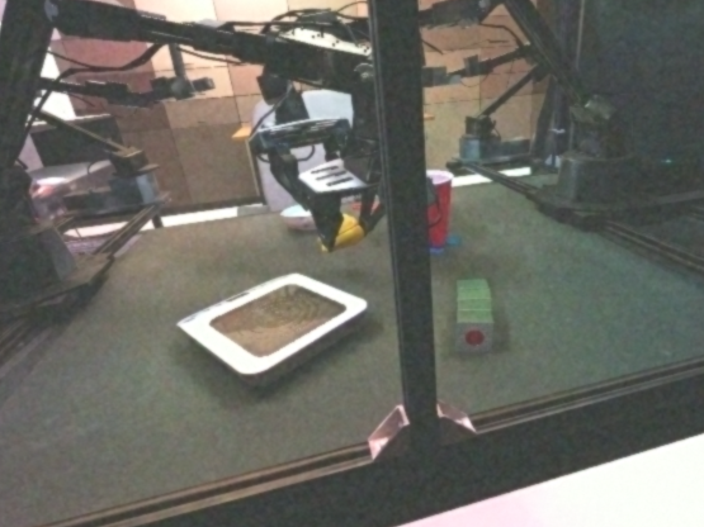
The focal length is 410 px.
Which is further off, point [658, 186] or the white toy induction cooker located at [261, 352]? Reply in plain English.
Between point [658, 186] and the white toy induction cooker located at [261, 352], the object deeper in the scene is point [658, 186].
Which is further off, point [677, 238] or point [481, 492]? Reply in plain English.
Between point [677, 238] and point [481, 492], the object deeper in the scene is point [677, 238].
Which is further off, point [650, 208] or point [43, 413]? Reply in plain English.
Between point [650, 208] and point [43, 413], the object deeper in the scene is point [650, 208].
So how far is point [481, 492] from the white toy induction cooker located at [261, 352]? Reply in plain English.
distance from point [481, 492] to the white toy induction cooker located at [261, 352] is roughly 9.2 inches
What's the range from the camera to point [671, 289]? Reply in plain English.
The camera sees point [671, 289] at a depth of 17.9 inches.
